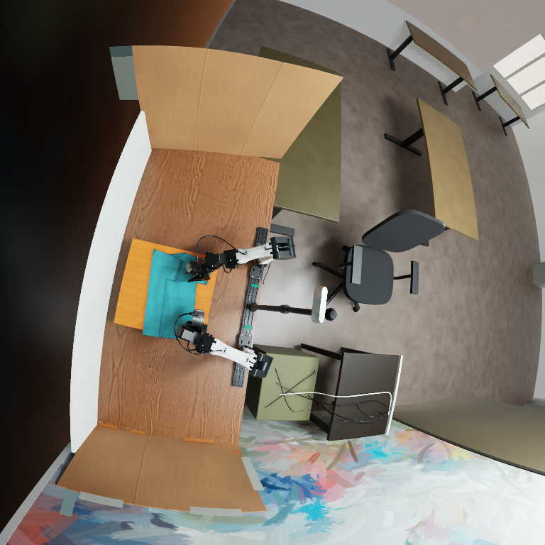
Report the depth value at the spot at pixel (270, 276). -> 2.35 m
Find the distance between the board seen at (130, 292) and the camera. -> 1.25 m
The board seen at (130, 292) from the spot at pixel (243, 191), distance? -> 0.85 m
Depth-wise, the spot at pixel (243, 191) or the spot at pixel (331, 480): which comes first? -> the spot at pixel (331, 480)
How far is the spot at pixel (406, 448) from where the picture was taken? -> 1.49 m
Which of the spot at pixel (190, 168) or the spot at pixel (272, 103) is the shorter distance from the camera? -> the spot at pixel (272, 103)
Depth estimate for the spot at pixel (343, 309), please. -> 2.53 m
